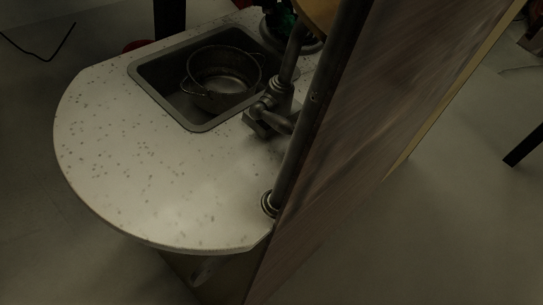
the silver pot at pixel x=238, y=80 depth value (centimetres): 73.8
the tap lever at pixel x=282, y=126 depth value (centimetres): 51.2
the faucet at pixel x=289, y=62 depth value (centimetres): 50.9
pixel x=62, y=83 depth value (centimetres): 131.1
